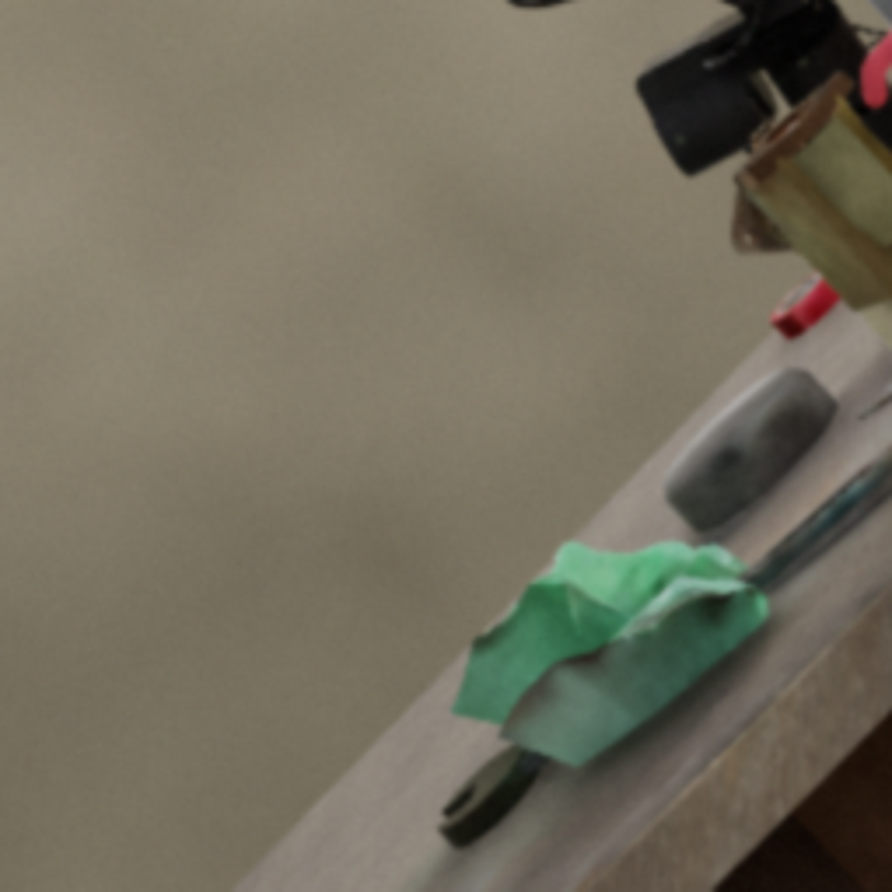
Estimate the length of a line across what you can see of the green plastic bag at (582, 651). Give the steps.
Real size: about 16.1 cm
Opposite edges: (497, 723), (710, 545)
Size in the image = sqrt((710 - 497)^2 + (723 - 545)^2) = 278 px
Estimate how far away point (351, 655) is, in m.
3.198
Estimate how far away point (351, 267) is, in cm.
324.2
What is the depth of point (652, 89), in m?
2.060
